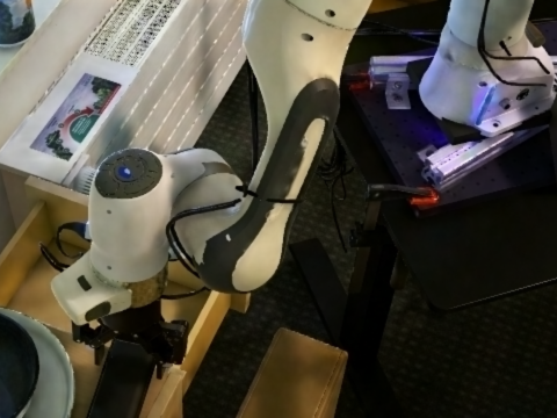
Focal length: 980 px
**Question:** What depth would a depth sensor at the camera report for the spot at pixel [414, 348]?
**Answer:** About 2.19 m from the camera.

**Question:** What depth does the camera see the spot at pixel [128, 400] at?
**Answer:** About 1.22 m from the camera.

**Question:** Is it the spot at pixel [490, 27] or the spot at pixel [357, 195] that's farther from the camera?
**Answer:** Looks like the spot at pixel [357, 195].

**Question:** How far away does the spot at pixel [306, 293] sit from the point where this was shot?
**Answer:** Roughly 2.26 m.

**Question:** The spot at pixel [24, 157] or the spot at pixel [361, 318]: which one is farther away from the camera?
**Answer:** The spot at pixel [361, 318], by depth.

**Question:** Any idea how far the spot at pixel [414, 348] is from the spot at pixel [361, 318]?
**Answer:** It's about 0.31 m.

